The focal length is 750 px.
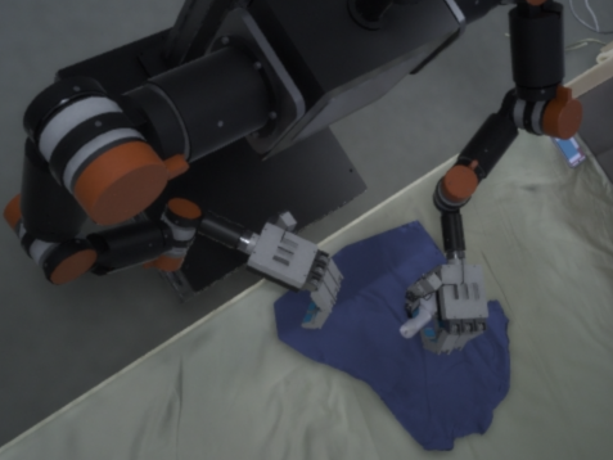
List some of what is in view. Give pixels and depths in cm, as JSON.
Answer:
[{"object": "smartphone", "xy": [573, 148], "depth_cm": 205.3}]

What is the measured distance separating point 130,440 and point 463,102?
163.4 cm

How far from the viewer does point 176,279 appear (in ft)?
5.528

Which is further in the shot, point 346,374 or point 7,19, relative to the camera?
point 7,19

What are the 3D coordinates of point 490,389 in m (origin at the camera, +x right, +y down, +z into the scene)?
(0.425, 0.370, 1.720)

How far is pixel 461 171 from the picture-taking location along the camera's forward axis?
1506 millimetres

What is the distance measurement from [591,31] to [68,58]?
1.992 m

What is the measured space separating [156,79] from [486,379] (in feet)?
3.506

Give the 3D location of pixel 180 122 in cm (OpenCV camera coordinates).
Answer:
(-17.8, -15.2, 106.6)

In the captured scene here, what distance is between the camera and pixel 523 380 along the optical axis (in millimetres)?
1782

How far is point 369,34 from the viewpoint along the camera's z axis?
1.150m

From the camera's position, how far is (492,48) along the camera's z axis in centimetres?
265.5

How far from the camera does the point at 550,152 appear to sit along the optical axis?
2.027 m

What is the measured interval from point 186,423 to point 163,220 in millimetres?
394

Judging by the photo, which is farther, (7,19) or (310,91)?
(7,19)

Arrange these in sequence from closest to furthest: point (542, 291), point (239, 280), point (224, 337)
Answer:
point (224, 337) → point (542, 291) → point (239, 280)

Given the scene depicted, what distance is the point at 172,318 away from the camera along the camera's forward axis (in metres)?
1.934

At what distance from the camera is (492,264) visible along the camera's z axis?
1842mm
